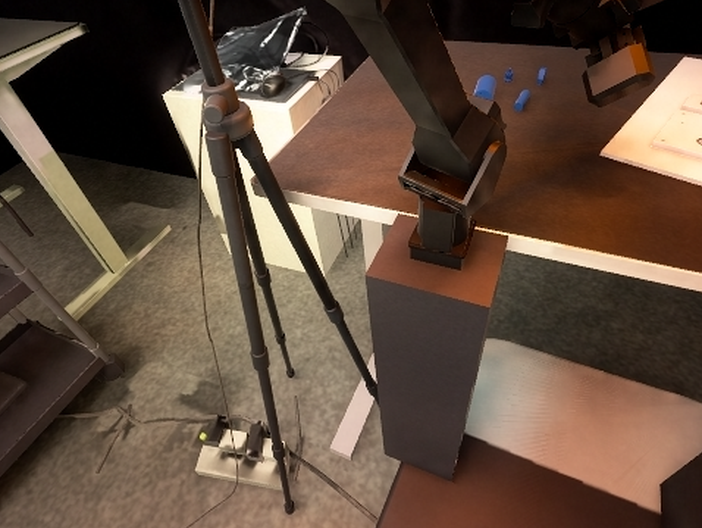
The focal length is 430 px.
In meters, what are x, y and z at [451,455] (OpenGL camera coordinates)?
(0.176, -0.334, -0.748)

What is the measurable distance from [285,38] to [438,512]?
128.8cm

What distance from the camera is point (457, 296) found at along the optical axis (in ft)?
1.488

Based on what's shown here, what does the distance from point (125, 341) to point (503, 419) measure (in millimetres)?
1289

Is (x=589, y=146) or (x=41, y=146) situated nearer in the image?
(x=589, y=146)

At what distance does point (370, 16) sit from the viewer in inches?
9.85

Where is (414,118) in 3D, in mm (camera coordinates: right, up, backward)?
(55, 126, -367)

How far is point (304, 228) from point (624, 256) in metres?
1.130

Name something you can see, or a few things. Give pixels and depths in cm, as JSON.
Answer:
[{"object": "cart", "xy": [55, 361], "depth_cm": 137.2}, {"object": "light stand", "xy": [229, 133], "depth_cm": 47.5}, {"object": "table", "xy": [21, 43], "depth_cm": 122.1}]

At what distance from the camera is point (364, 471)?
1153 mm

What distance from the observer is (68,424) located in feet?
4.377

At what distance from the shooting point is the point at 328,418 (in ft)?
4.149

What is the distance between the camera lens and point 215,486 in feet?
3.825

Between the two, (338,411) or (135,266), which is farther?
(135,266)

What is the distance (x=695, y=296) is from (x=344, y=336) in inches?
52.30

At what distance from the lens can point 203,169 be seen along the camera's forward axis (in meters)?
1.471

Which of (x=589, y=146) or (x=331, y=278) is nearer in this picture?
(x=589, y=146)

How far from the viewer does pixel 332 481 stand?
1.133 meters
